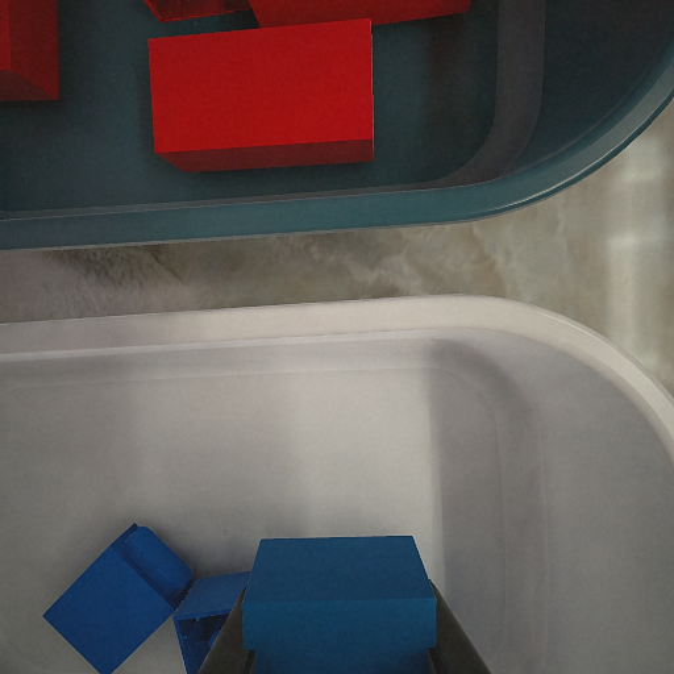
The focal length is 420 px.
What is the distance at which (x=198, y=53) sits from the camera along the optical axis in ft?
0.396

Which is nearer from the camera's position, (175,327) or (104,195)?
(175,327)

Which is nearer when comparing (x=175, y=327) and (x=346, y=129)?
(x=175, y=327)

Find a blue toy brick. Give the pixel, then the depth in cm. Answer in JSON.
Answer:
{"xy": [123, 575], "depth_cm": 14.5}

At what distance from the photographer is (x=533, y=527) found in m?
0.142

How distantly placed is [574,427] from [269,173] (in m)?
0.123

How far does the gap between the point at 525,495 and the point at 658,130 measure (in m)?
0.126

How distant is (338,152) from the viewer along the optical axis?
0.128m

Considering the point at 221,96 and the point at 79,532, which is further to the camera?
the point at 79,532

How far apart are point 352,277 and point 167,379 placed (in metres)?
0.077

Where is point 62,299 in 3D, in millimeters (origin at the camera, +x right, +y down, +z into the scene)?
(-104, -14, 159)

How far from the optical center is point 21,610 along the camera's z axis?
168 millimetres

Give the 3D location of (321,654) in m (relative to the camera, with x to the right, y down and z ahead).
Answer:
(-0.002, 0.053, 0.070)

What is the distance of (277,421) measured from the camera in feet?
0.497

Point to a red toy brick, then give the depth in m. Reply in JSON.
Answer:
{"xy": [246, 112], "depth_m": 0.121}

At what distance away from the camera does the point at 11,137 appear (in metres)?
0.153

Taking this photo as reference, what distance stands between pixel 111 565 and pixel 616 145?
0.184 metres

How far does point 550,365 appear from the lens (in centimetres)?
9.9

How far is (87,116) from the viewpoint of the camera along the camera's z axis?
0.149 metres
